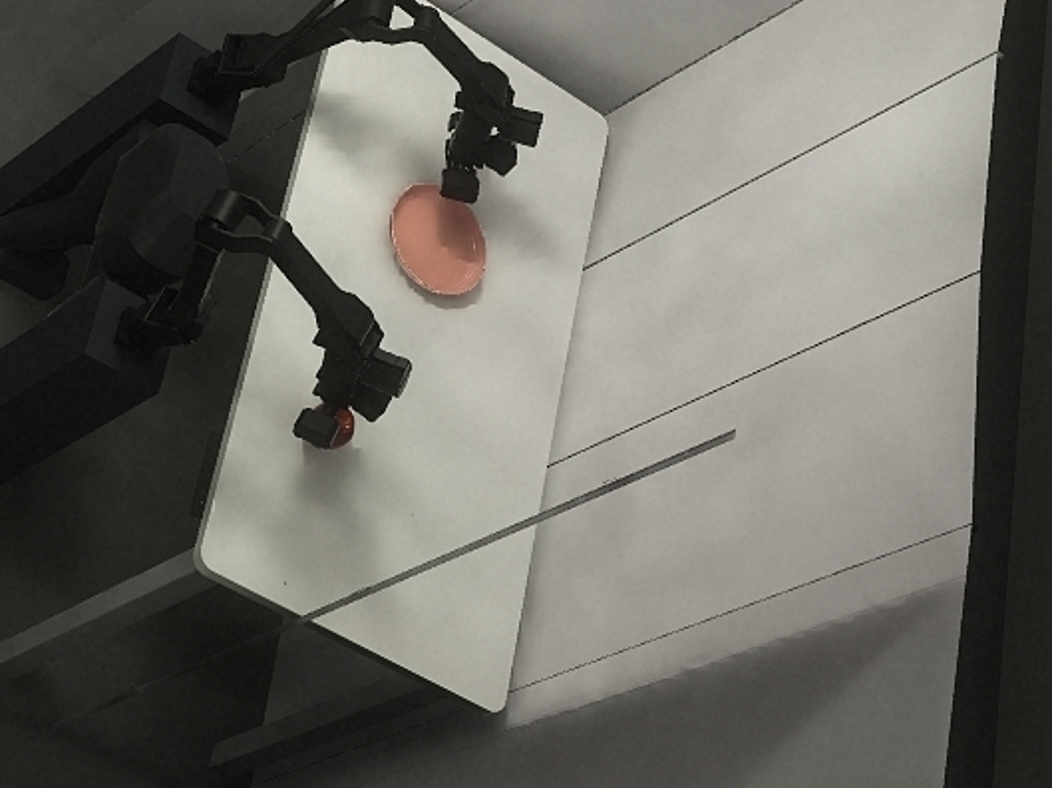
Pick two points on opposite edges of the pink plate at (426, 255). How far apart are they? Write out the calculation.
Actual span ≈ 19.7 cm
Edges: (411, 187), (463, 292)
Span in the image = √((463 - 411)² + (292 - 187)²) = 117 px
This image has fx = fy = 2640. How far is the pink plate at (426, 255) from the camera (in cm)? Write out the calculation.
Distance = focal length × actual span / span in the image = 2640 × 19.7 / 117 = 444.5 cm
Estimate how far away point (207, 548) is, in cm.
394.3
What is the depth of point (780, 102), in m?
4.408
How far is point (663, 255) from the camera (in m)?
4.451
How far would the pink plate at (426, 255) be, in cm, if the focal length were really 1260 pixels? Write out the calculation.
Distance = focal length × actual span / span in the image = 1260 × 19.7 / 117 = 212.2 cm
